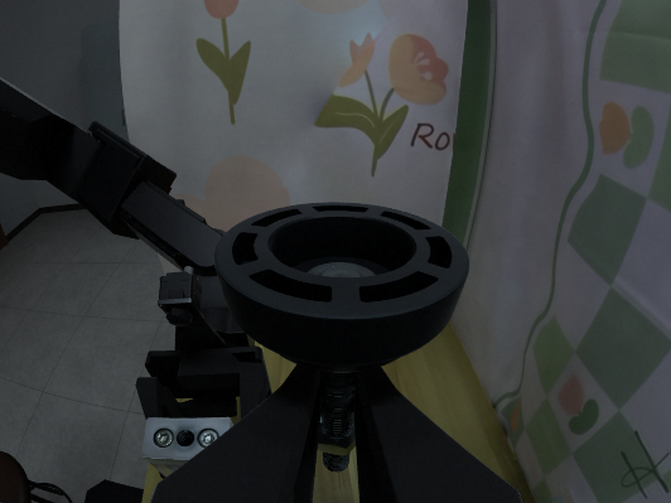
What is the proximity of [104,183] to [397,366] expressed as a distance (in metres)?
0.568

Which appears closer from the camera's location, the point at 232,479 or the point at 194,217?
the point at 232,479

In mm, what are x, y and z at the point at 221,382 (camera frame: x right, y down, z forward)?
(-89, 102, 222)

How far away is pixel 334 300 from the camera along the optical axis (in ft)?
0.171

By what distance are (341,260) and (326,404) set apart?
48 millimetres

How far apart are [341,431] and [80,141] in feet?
1.483

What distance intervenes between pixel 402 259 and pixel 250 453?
5.8 cm

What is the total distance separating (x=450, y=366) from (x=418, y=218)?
573 millimetres

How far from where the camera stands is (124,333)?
1498 mm

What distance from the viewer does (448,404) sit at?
1.632 ft

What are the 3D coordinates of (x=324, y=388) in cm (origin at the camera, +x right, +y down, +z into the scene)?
(-0.4, 4.3, 9.2)

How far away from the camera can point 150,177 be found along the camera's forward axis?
0.341 m

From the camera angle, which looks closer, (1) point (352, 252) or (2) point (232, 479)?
(2) point (232, 479)

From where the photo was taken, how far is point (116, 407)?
3.640 ft

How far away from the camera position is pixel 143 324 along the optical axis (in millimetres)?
1574

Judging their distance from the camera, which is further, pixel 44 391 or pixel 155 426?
pixel 44 391

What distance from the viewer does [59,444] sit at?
2.833ft

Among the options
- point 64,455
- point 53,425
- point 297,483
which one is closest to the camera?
point 297,483

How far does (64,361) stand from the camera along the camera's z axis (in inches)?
49.31

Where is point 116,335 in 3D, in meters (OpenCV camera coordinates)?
(-1.247, 0.489, 1.474)

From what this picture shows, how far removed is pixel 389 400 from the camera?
0.215ft

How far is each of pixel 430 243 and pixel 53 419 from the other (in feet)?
6.033

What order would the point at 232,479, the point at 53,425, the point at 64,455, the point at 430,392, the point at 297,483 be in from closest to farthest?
the point at 232,479 < the point at 297,483 < the point at 430,392 < the point at 64,455 < the point at 53,425
